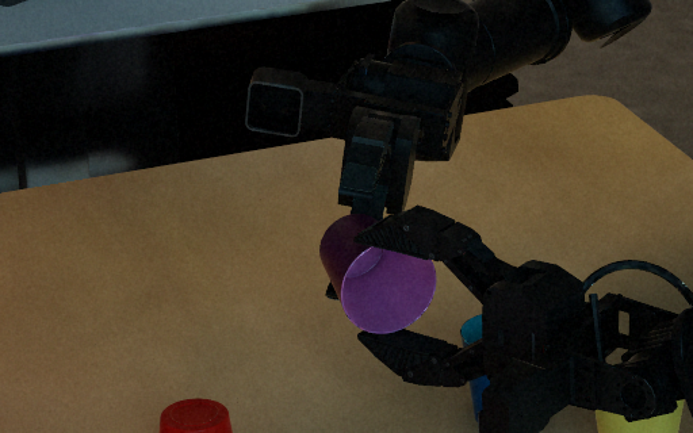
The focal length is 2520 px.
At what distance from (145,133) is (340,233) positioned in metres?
1.358

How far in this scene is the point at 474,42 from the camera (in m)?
2.227

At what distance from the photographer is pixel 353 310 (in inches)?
75.68

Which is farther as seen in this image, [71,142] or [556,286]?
[71,142]

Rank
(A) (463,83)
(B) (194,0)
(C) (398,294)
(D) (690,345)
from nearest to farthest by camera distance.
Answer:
(D) (690,345) → (C) (398,294) → (A) (463,83) → (B) (194,0)

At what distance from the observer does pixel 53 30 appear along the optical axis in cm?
296.8

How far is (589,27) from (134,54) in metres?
0.952

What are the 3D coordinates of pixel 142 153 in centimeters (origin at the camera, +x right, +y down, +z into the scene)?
(-26.4, -8.1, 326.7)

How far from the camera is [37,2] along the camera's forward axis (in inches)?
120.43

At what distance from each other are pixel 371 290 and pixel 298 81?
237 millimetres

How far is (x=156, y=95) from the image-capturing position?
127.61 inches

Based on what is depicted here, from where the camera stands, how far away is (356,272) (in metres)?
1.975

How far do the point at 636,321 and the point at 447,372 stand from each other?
14.6 cm

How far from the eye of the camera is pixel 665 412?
1.755m

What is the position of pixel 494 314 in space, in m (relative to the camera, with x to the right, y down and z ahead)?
(0.106, 0.070, 1.809)

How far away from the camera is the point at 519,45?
2.309 m

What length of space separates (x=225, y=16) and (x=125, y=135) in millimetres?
313

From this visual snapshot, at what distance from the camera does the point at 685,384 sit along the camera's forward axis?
68.80 inches

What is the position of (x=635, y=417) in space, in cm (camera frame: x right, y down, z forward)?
(20.2, 14.0, 176.0)

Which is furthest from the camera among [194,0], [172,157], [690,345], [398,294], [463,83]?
[172,157]

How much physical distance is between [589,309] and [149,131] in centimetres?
150.3

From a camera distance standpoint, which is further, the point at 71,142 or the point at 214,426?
the point at 71,142

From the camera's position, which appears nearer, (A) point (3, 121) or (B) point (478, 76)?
(B) point (478, 76)
